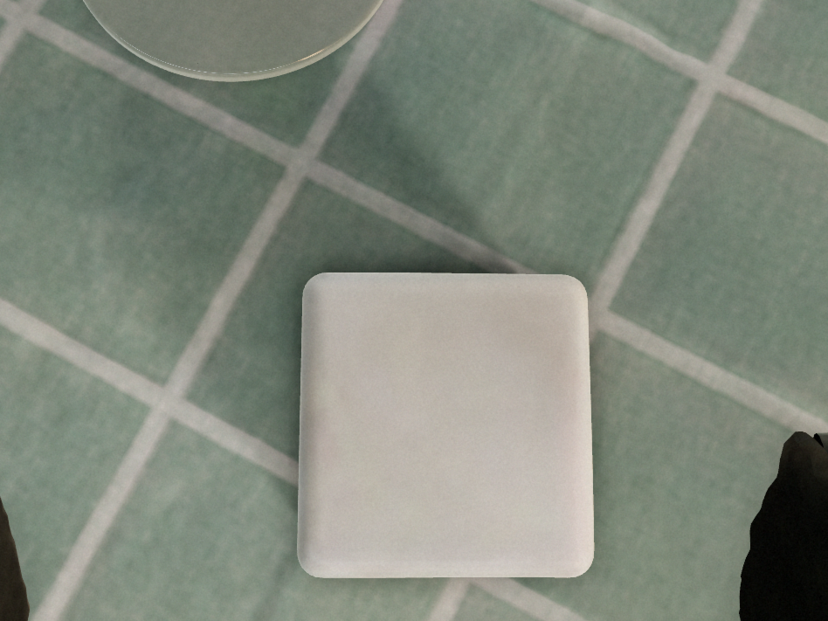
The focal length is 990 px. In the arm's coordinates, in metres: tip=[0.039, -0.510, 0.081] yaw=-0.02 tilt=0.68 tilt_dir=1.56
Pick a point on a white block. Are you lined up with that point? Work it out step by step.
White block: at (394, 385)
Going straight down, the gripper lands at: (392, 503)
Offset right in the picture ≈ 0.001 m
Offset up in the picture ≈ 0.013 m
Picture right, in the arm's axes = (cos(yaw), sin(yaw)) = (cos(-0.02), sin(-0.02)) = (1.000, -0.020)
Picture up, in the arm's axes = (-sin(yaw), cos(yaw)) = (0.020, 1.000)
Move = offset right × picture right + offset up × picture up = 0.001 × (1.000, -0.020) + 0.013 × (0.020, 1.000) = (0.001, 0.013) m
New position = tip + move = (0.039, -0.510) + (0.001, 0.013) = (0.040, -0.497) m
Distance to move = √(0.001² + 0.013²) = 0.013 m
Lined up (within 0.02 m)? 0.013 < 0.02, so yes
